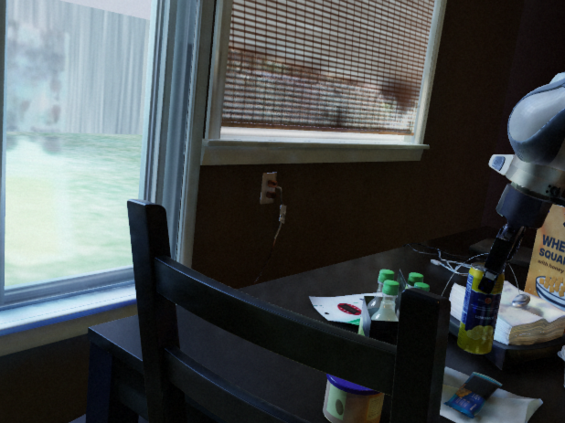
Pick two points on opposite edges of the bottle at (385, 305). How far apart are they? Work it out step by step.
True span ≈ 4.3 cm
Opposite edges: (384, 320), (386, 294)
Span in pixels = √((386 - 384)² + (320 - 294)²) = 26 px
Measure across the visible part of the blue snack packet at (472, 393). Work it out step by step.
True span ≈ 4.9 cm
Opposite edges: (462, 384), (484, 404)
Span in pixels = √((484 - 462)² + (404 - 384)²) = 30 px
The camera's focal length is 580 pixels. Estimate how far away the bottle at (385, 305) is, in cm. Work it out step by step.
Distance = focal length × true span / span in pixels = 580 × 4.3 / 26 = 95.9 cm
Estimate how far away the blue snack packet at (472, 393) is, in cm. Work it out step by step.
Distance = focal length × true span / span in pixels = 580 × 4.9 / 30 = 94.7 cm
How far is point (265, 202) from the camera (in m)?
2.102
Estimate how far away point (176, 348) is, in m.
0.748
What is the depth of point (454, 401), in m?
0.890
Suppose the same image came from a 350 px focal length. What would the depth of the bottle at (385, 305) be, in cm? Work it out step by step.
Distance = focal length × true span / span in pixels = 350 × 4.3 / 26 = 57.9 cm
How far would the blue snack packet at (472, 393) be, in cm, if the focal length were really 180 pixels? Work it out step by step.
Distance = focal length × true span / span in pixels = 180 × 4.9 / 30 = 29.4 cm
